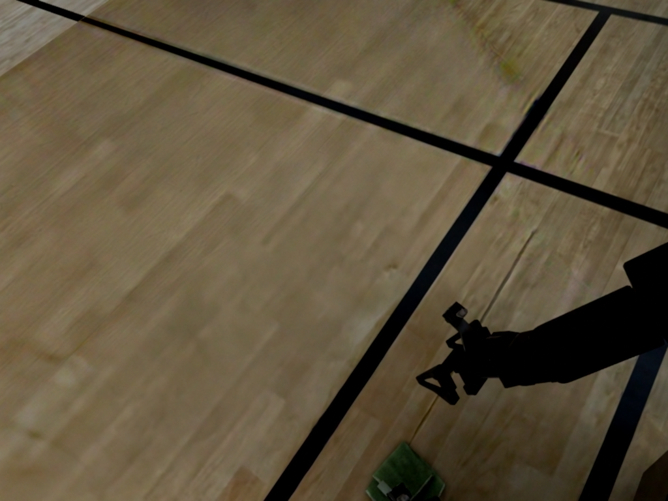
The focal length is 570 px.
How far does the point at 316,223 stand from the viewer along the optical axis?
139.9 cm

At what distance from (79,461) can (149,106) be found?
1.092 meters

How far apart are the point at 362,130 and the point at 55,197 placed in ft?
2.868

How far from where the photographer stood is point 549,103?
1547mm

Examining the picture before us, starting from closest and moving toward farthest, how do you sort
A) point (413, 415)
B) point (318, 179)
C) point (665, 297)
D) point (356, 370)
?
point (665, 297) < point (413, 415) < point (356, 370) < point (318, 179)

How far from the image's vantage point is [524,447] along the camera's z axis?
1.021 m

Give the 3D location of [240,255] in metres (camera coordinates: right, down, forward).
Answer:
(-0.226, 0.012, 1.370)

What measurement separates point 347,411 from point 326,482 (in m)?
0.136

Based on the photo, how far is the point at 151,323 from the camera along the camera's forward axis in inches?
50.63

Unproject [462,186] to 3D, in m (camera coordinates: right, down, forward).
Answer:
(0.319, -0.160, 1.410)

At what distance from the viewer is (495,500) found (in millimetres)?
976

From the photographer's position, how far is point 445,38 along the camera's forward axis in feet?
5.853

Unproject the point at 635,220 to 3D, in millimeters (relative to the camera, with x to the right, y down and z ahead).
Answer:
(682, -67, 1282)

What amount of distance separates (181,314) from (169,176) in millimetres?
460

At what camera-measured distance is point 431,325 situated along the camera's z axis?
3.910 ft

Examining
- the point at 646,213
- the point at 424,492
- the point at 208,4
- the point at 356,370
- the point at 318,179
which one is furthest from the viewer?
the point at 208,4

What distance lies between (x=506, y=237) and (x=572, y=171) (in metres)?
0.266

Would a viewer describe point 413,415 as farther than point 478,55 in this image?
No

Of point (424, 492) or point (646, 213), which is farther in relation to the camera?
point (646, 213)

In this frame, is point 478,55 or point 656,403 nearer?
point 656,403

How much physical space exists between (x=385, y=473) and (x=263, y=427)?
25.3 centimetres

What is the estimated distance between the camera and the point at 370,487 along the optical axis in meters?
1.009

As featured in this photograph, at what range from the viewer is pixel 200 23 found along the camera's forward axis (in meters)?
2.025
